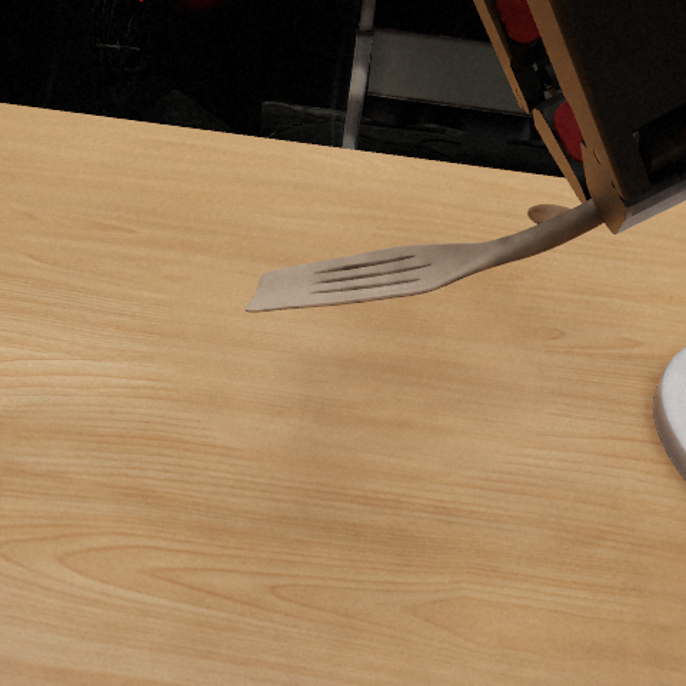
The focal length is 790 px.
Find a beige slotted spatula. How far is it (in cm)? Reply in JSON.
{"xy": [297, 287], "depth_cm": 35.2}
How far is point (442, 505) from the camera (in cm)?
37.2
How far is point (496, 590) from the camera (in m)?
0.336
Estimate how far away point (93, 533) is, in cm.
33.9
